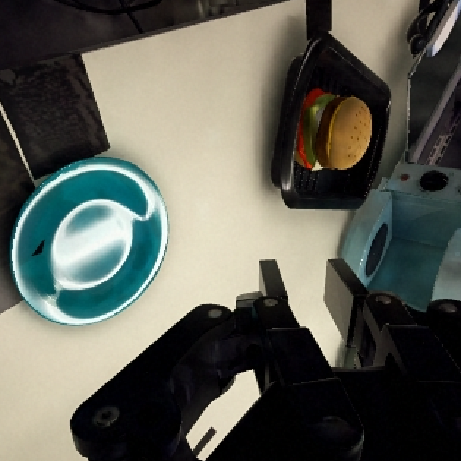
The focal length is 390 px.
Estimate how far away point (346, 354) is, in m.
0.743
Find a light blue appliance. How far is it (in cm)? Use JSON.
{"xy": [454, 204], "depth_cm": 53.1}
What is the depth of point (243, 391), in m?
0.476
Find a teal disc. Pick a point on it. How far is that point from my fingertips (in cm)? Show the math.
Where the fingertips would meet: pixel (299, 279), depth ≈ 17.2 cm
Teal disc: pixel (73, 271), depth ≈ 23.6 cm
Forward = object depth − fingertip depth = 23.6 − 17.2 = 6.4 cm
Right of the fingertips ≈ -12.6 cm
Down from the fingertips ≈ -0.5 cm
Distance = √(forward² + right² + down²) = √(6.4² + (-12.6)² + (-0.5)²) = 14.1 cm
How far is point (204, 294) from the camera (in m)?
0.354
